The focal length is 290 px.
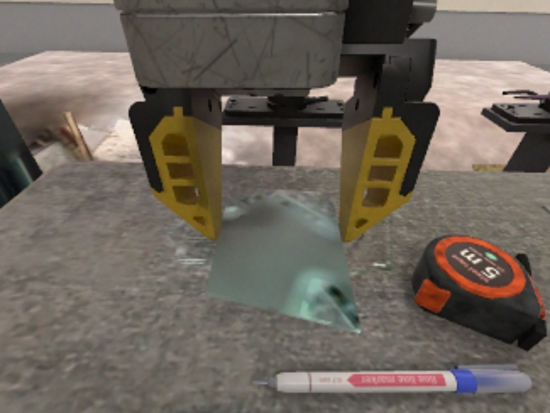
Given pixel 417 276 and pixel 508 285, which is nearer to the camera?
pixel 508 285

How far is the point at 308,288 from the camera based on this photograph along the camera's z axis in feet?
0.418

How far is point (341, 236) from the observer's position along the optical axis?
15.3 centimetres

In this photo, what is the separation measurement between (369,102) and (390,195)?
0.134 ft

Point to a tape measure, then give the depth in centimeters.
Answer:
(498, 300), 16.5 centimeters

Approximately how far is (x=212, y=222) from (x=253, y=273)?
0.032 metres

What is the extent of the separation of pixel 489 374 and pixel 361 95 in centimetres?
16.0

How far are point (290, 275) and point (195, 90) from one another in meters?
0.089

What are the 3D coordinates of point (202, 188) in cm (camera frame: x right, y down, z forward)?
(-3.3, -0.7, 13.2)

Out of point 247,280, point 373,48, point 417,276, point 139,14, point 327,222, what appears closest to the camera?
point 139,14

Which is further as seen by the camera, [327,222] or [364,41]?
[327,222]

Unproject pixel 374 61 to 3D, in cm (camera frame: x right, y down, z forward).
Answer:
(3.7, -5.3, 11.3)

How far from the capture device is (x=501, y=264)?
185 millimetres

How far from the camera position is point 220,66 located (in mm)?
55

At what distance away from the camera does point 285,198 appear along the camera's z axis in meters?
0.180

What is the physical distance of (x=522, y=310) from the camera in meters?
0.160

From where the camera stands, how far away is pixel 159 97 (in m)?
0.115

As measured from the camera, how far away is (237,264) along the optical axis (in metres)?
0.138
